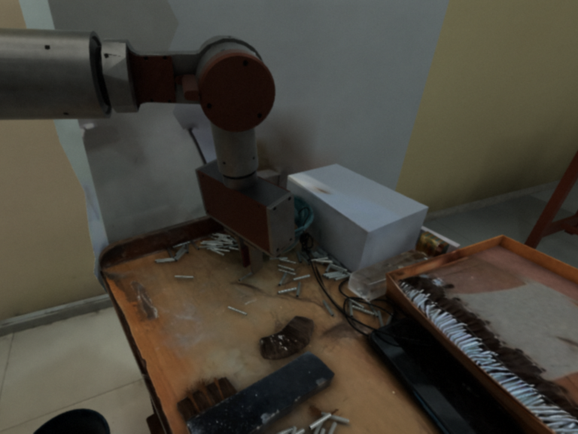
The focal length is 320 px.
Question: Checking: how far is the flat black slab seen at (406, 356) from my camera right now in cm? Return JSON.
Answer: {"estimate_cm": 42.2}

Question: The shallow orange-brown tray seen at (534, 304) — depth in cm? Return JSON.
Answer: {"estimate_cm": 49.7}

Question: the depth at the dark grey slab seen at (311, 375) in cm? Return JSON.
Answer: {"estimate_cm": 37.7}

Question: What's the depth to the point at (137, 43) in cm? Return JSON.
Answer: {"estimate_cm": 44.6}

